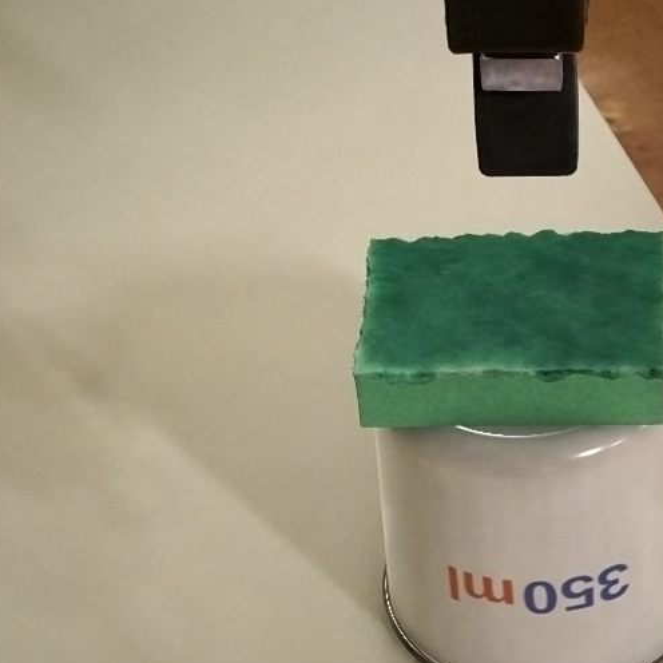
Let me know the depth of the point at <423, 68>. In metres, please. A rough figure will do. Just the number. Answer: 0.86
What's the z-distance of the white mug at <580, 574> from the camera? In metres, please. A rough figure will do. Just the number. Answer: 0.55
Does the point at <519, 491> lie beyond 0.3 meters of the camera? Yes or no? Answer: yes
I'd like the distance from the camera to the point at <655, 366>. In metres, please. A rough figure will do. Just the number. Answer: 0.52
Where along the depth axis is the green sponge at <465, 322>, counting from the camera? In metres, please. A rough figure will do. Just the number. Answer: 0.55
Which of the point at <235, 420> and the point at <544, 529> is the camera farther from? Answer: point at <235, 420>
